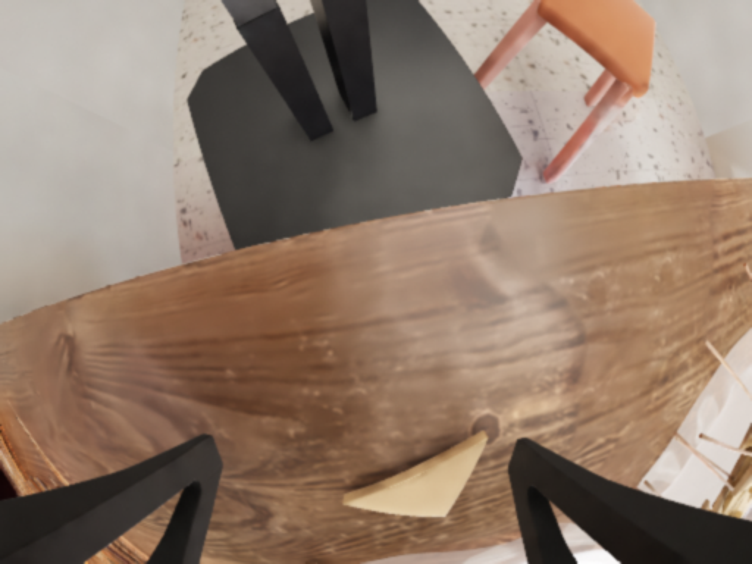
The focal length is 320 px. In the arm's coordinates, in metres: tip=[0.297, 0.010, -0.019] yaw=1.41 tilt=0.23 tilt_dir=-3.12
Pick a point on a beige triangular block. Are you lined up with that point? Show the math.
Beige triangular block: pixel (451, 466)
Going straight down, the gripper lands at: (370, 409)
Gap right in the picture ≈ 0.031 m
Gap up in the picture ≈ -0.019 m
Picture right, in the arm's axes = (cos(yaw), sin(yaw)) = (cos(1.41), sin(1.41)) = (0.160, 0.987)
Picture up, in the arm's axes = (-sin(yaw), cos(yaw)) = (-0.987, 0.160)
Move = gap right × picture right + gap up × picture up = 0.031 × (0.160, 0.987) + (-0.019) × (-0.987, 0.160) = (0.024, 0.028) m
Goal = tip + move = (0.297, 0.010) + (0.024, 0.028) = (0.321, 0.038) m
Length of the move = √(0.024² + 0.028²) = 0.037 m
Lined up (within 0.02 m)? 0.037 ≥ 0.02, so no
